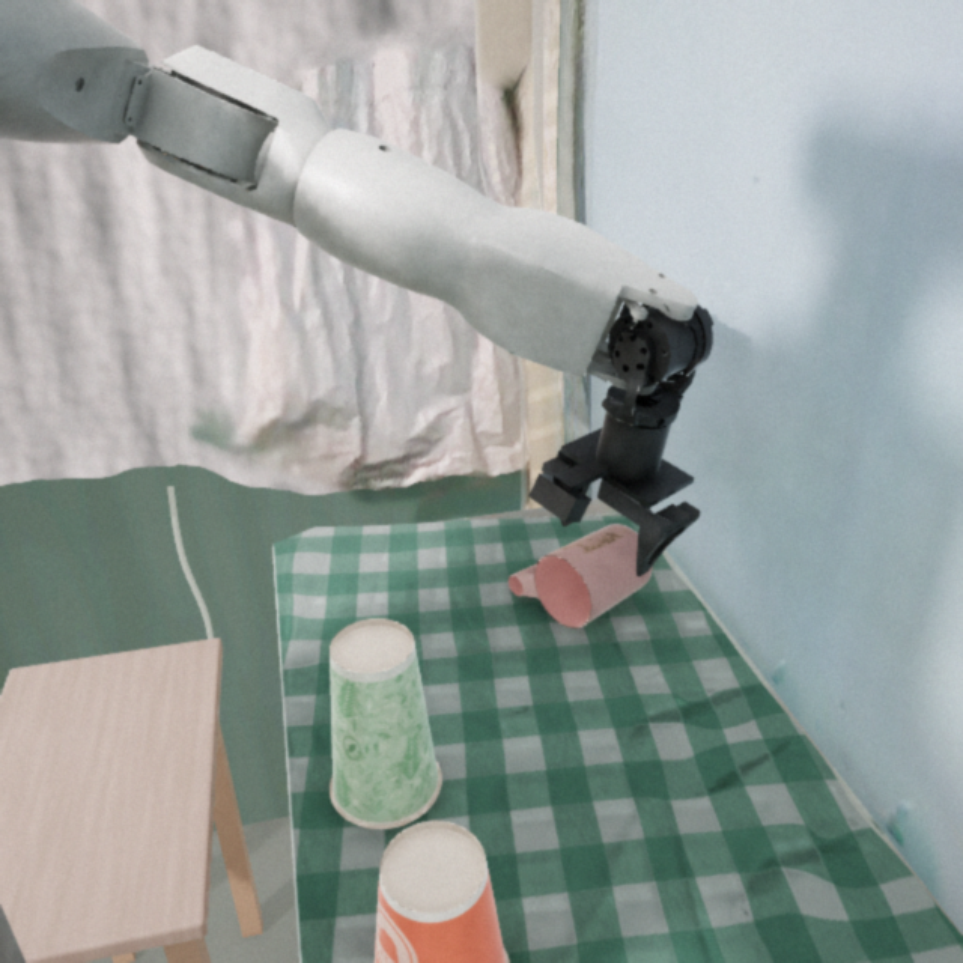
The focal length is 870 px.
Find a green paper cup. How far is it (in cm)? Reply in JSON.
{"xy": [364, 712], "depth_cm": 59.6}
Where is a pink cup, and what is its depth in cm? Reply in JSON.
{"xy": [604, 578], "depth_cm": 80.7}
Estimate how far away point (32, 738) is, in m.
0.994
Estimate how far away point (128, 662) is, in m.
1.105
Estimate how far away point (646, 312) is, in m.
0.666
